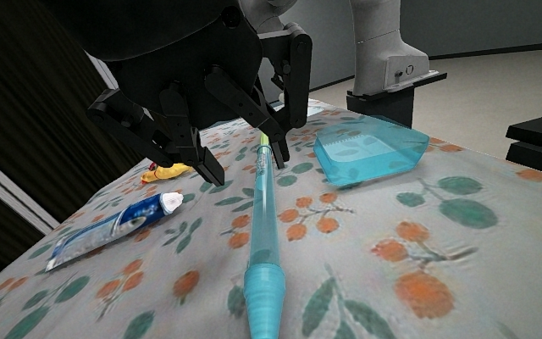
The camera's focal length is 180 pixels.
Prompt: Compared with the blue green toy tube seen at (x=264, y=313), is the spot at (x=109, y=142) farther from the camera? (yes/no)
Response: yes

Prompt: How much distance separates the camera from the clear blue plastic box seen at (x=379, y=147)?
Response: 28.8 cm

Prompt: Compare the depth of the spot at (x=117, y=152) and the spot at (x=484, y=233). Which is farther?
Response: the spot at (x=117, y=152)

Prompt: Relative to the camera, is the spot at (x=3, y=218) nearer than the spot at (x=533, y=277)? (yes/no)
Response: no

